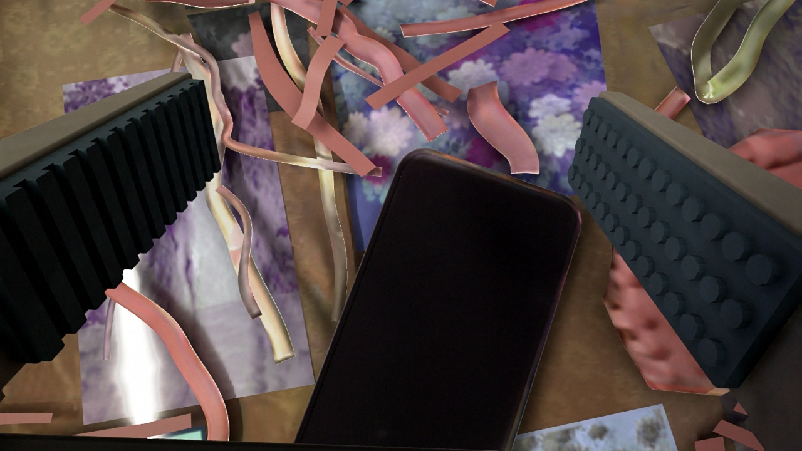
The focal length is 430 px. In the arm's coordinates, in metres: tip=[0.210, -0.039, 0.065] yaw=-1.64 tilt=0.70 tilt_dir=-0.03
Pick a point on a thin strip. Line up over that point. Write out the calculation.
Thin strip: pixel (112, 302)
Where the gripper would land: (401, 189)
Gap right in the picture ≈ -0.123 m
Gap up in the picture ≈ -0.052 m
Picture right, in the arm's axes = (cos(yaw), sin(yaw)) = (cos(-1.64), sin(-1.64)) = (-0.069, -0.998)
Picture up, in the arm's axes = (-sin(yaw), cos(yaw)) = (0.998, -0.069)
Move = gap right · picture right + gap up · picture up = -0.123 · (-0.069, -0.998) + (-0.052) · (0.998, -0.069) = (-0.043, 0.126) m
Goal = tip + move = (0.210, -0.039) + (-0.043, 0.126) = (0.167, 0.087) m
Distance to move = √((-0.043)² + 0.126²) = 0.133 m
Lined up before the move (within 0.02 m)? 0.133 ≥ 0.02, so no
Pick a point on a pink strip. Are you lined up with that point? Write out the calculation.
Pink strip: pixel (171, 332)
Where the gripper would land: (401, 189)
Gap right in the picture ≈ -0.097 m
Gap up in the picture ≈ -0.064 m
Picture right, in the arm's axes = (cos(yaw), sin(yaw)) = (cos(-1.64), sin(-1.64)) = (-0.069, -0.998)
Picture up, in the arm's axes = (-sin(yaw), cos(yaw)) = (0.998, -0.069)
Move = gap right · picture right + gap up · picture up = -0.097 · (-0.069, -0.998) + (-0.064) · (0.998, -0.069) = (-0.057, 0.101) m
Goal = tip + move = (0.210, -0.039) + (-0.057, 0.101) = (0.153, 0.062) m
Distance to move = √((-0.057)² + 0.101²) = 0.116 m
Lined up (within 0.02 m)? 0.116 ≥ 0.02, so no
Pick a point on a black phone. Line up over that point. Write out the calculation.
Black phone: pixel (450, 325)
Where the gripper would land: (401, 189)
Gap right in the picture ≈ 0.021 m
Gap up in the picture ≈ -0.055 m
Picture right, in the arm's axes = (cos(yaw), sin(yaw)) = (cos(-1.64), sin(-1.64)) = (-0.069, -0.998)
Picture up, in the arm's axes = (-sin(yaw), cos(yaw)) = (0.998, -0.069)
Move = gap right · picture right + gap up · picture up = 0.021 · (-0.069, -0.998) + (-0.055) · (0.998, -0.069) = (-0.056, -0.017) m
Goal = tip + move = (0.210, -0.039) + (-0.056, -0.017) = (0.154, -0.056) m
Distance to move = √((-0.056)² + (-0.017)²) = 0.059 m
Lined up before the move (within 0.02 m)? 0.059 ≥ 0.02, so no
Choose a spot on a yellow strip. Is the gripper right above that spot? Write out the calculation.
Yellow strip: pixel (732, 72)
Where the gripper would land: (401, 189)
Gap right in the picture ≈ 0.141 m
Gap up in the picture ≈ 0.057 m
Picture right, in the arm's axes = (cos(yaw), sin(yaw)) = (cos(-1.64), sin(-1.64)) = (-0.069, -0.998)
Picture up, in the arm's axes = (-sin(yaw), cos(yaw)) = (0.998, -0.069)
Move = gap right · picture right + gap up · picture up = 0.141 · (-0.069, -0.998) + 0.057 · (0.998, -0.069) = (0.047, -0.145) m
Goal = tip + move = (0.210, -0.039) + (0.047, -0.145) = (0.257, -0.184) m
Distance to move = √(0.047² + (-0.145)²) = 0.152 m
Lined up (within 0.02 m)? 0.152 ≥ 0.02, so no
